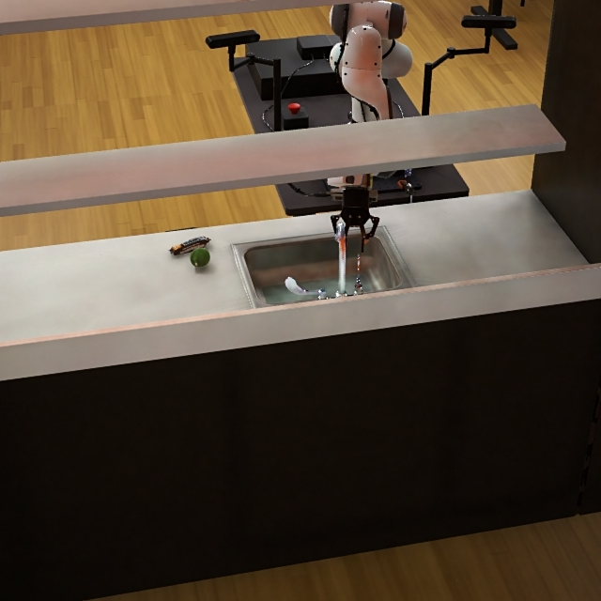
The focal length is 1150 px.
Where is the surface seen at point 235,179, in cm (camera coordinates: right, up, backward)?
(-15.5, 28.7, -274.6)

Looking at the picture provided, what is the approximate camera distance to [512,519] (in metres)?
3.648

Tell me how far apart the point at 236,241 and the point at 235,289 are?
0.256m

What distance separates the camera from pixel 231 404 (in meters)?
3.131

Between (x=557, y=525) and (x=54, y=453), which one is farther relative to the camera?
(x=557, y=525)

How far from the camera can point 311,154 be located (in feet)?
9.314

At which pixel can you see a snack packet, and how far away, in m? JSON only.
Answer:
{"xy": [186, 249], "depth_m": 3.403}

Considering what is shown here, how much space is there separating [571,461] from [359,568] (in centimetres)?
73.2

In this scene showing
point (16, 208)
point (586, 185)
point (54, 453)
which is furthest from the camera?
point (586, 185)

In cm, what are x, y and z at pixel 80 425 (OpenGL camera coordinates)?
(-58.4, -33.3, -305.9)

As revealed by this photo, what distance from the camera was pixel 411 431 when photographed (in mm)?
3336

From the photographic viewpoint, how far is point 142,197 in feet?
8.909

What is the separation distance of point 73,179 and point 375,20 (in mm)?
1017

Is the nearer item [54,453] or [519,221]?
[54,453]

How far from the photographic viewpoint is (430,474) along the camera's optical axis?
3.453m

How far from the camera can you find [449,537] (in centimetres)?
363.0

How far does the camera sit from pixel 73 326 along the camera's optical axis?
10.200 feet

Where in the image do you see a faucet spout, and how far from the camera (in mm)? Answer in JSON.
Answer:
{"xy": [340, 229], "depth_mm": 3052}

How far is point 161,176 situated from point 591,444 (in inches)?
64.50
